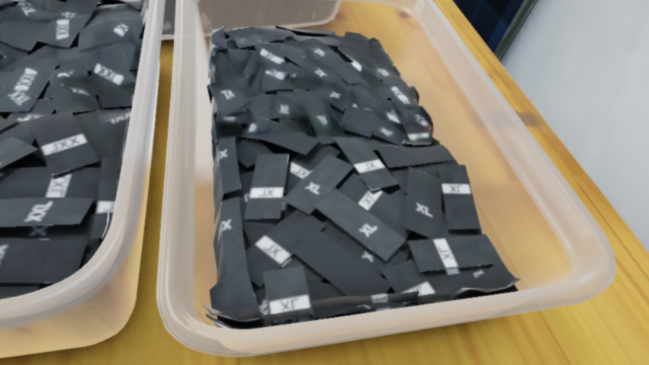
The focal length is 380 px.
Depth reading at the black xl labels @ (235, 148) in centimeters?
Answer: I'd say 13.6cm.
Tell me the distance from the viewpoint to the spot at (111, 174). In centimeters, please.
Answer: Its depth is about 10.9cm.
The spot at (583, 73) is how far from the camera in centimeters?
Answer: Depth: 19.4cm.
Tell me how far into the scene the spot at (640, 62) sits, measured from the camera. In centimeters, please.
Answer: 16.7cm, roughly.
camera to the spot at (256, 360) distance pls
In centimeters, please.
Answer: Close to 11.3cm.
